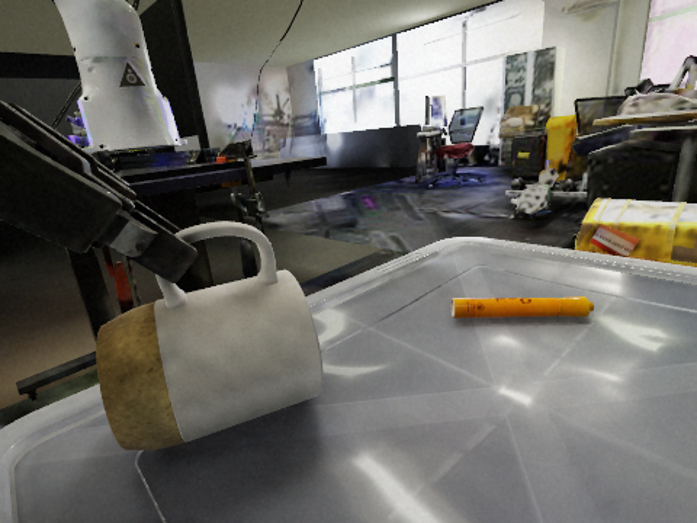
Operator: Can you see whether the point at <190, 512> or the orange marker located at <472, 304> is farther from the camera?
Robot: the orange marker located at <472, 304>
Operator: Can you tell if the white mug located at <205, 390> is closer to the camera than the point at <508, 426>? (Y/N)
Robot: Y
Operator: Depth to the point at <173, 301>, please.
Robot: 21.1 centimeters
